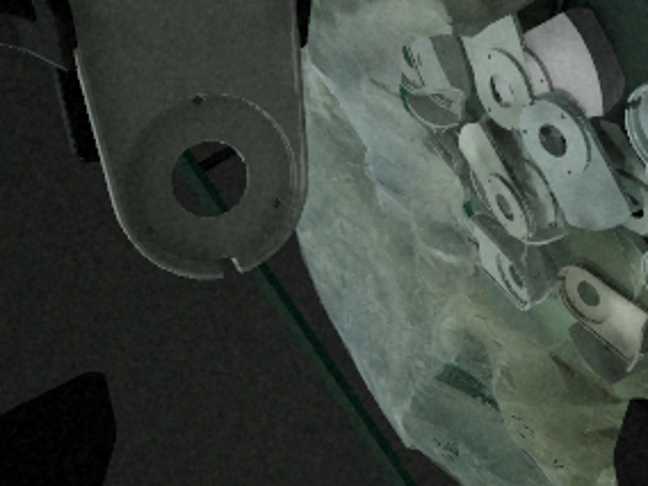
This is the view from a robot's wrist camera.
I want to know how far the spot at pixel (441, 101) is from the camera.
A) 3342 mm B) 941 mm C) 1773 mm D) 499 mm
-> D)
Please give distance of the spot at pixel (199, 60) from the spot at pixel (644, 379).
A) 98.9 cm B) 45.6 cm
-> B)
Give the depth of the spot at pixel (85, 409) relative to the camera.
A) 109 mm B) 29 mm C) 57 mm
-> A)
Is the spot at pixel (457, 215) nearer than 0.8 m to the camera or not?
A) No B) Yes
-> B)
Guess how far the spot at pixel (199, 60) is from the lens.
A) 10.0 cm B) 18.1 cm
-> B)
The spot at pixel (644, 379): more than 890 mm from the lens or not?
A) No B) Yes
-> A)
